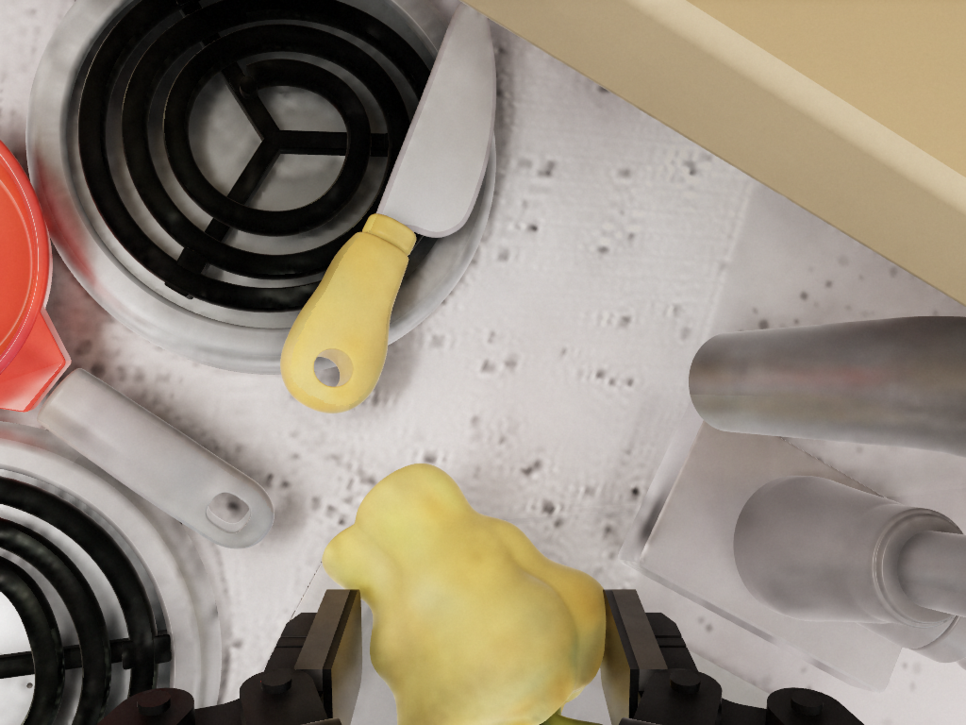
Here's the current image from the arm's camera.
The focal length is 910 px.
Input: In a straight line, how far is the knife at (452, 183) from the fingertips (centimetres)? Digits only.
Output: 13.0
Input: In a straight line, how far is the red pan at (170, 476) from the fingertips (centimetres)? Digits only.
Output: 9.2
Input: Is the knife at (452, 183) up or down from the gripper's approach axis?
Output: up
